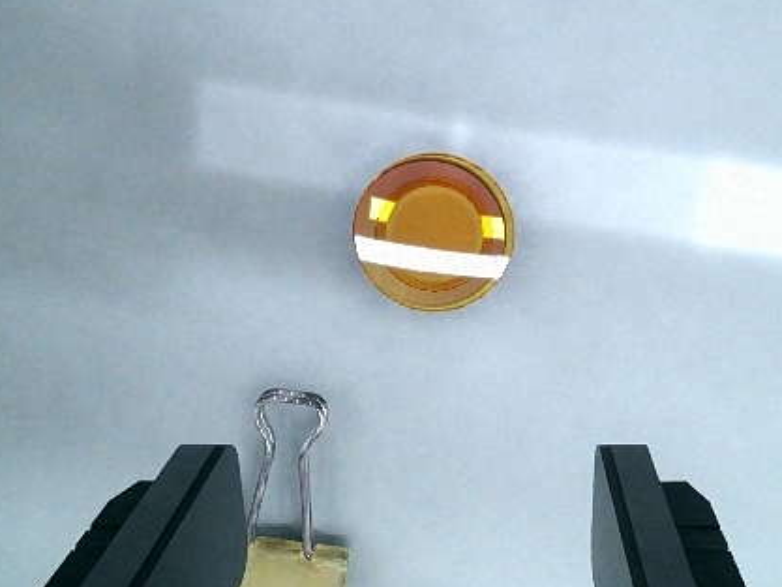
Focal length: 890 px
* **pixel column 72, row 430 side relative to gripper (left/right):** Left.
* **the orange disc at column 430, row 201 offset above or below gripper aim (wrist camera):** Up 3.2 centimetres.
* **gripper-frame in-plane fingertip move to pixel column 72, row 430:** Left 8.2 centimetres / down 2.3 centimetres.
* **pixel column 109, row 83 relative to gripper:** Left 6.3 centimetres / up 5.1 centimetres / forward 6.8 centimetres.
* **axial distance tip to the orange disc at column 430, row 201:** 5.4 centimetres.
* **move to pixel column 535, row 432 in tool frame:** Right 2.0 centimetres / down 2.3 centimetres / forward 6.7 centimetres.
